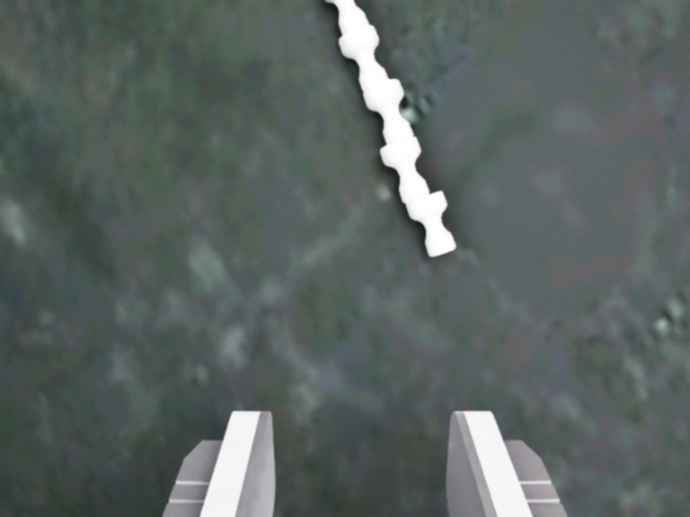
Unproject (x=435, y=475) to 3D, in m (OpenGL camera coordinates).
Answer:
(0.025, -0.059, -0.173)

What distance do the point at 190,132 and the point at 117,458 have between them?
91 millimetres

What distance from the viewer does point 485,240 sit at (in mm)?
174

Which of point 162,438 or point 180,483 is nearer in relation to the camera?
point 180,483

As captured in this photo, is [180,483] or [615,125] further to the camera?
[615,125]

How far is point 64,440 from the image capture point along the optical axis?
6.82 inches

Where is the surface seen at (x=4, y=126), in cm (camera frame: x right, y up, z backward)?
(-9.3, 3.6, -17.4)

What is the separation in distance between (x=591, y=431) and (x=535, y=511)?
0.278ft

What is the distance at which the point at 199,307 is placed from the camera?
6.84 inches

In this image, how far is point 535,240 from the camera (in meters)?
0.174

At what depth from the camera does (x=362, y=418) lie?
173 millimetres

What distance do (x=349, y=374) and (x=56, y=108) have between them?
0.108 metres

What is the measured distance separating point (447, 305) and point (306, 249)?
41 millimetres

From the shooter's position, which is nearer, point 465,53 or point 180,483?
point 180,483

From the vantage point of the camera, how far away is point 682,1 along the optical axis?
0.573 ft

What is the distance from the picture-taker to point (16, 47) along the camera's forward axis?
174 mm

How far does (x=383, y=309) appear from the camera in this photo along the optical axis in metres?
0.174
